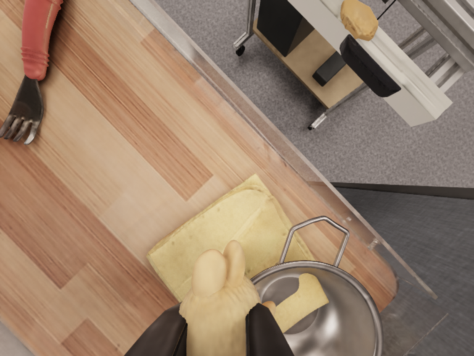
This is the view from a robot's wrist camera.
Of the fork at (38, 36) and the silver metal bowl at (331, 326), the one with less distance to the fingertips is the silver metal bowl.
